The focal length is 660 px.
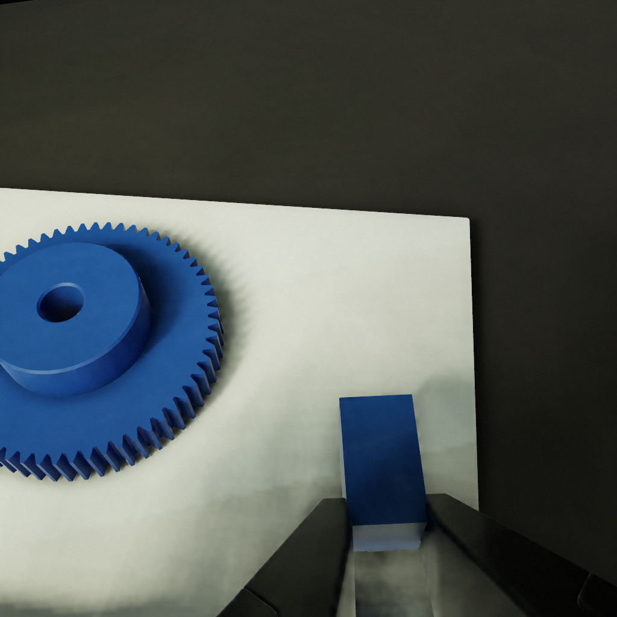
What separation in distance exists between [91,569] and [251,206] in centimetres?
9.7

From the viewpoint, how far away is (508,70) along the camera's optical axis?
0.216m

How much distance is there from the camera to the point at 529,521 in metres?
0.136

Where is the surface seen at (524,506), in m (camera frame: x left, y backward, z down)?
(-0.045, -0.137, 0.041)

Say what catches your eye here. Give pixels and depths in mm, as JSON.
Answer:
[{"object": "blue rectangular block", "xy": [395, 476], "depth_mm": 102}]

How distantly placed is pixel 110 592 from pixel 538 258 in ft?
0.421

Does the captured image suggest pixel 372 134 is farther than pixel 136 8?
No

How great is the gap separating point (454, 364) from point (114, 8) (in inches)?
7.37

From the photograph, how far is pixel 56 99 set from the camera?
215mm

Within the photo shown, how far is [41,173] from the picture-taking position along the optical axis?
19.6cm

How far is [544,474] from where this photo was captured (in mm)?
141

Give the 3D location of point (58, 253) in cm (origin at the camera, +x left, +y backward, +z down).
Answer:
(5.5, -14.4, -1.2)

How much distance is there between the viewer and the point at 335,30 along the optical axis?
231 mm

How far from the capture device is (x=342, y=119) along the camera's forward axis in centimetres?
20.5

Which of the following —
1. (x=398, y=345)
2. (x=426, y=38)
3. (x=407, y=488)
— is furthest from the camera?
(x=426, y=38)

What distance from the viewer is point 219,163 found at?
19.6 cm

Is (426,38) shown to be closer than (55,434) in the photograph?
No

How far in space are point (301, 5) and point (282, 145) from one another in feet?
0.241
